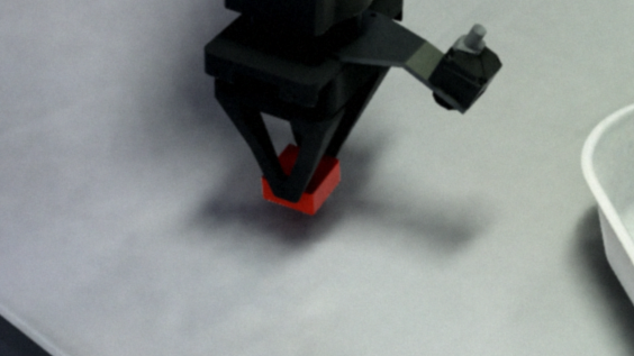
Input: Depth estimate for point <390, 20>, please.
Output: 43.6 inches
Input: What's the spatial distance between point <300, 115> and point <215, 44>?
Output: 2.2 inches
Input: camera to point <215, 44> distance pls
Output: 43.0 inches
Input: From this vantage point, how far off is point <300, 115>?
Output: 43.0 inches
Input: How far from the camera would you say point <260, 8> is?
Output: 42.1 inches
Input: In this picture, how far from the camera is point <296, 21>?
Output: 41.8 inches
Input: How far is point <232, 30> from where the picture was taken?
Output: 43.4 inches
